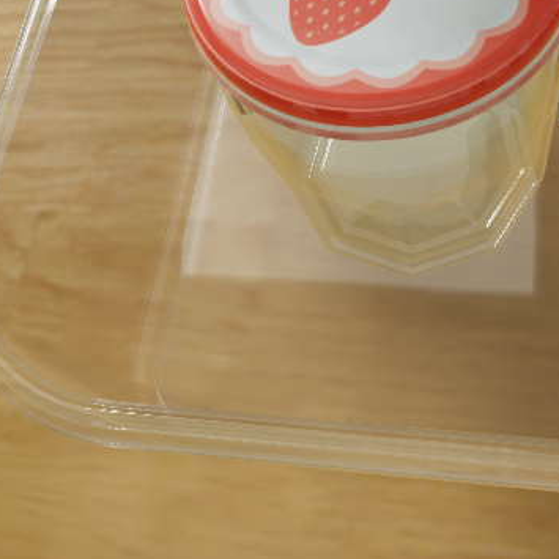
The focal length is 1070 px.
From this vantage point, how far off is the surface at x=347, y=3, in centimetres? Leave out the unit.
20.3
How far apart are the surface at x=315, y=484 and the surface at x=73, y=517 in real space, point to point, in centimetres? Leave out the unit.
6.0
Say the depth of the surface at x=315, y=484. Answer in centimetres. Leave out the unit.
26.9
